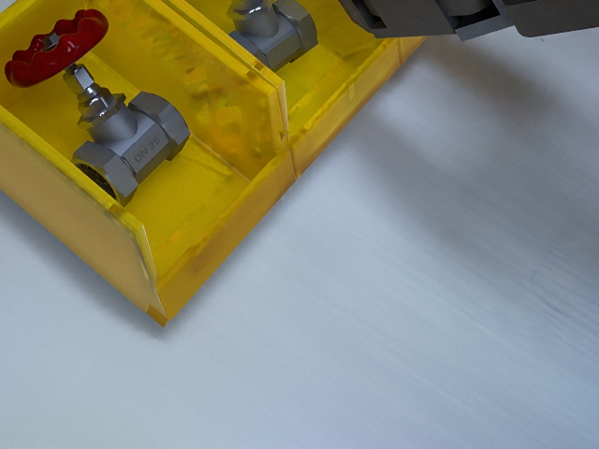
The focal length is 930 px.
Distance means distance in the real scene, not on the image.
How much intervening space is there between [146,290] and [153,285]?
1.6 cm

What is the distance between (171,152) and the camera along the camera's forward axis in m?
0.543

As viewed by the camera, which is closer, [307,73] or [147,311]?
[147,311]

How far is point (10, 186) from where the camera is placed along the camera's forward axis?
52.0 cm

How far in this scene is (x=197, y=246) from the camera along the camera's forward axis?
503 millimetres

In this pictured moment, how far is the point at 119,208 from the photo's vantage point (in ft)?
1.500

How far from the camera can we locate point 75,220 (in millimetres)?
494

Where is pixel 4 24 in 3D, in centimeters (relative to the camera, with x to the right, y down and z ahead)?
(-15.6, -10.6, 48.8)

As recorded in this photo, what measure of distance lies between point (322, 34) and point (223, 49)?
129 millimetres

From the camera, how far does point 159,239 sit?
21.30 inches

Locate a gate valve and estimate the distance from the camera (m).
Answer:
(112,158), 0.507 m

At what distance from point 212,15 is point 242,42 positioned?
0.066 metres

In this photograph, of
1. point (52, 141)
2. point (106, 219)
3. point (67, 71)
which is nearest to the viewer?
point (106, 219)

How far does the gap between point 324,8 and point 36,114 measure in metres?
0.200

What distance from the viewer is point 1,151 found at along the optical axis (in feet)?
1.614

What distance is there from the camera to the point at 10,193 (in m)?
0.528

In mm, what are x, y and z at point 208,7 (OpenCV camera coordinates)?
(-62, -147, 625)

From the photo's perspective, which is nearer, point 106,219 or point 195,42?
point 106,219
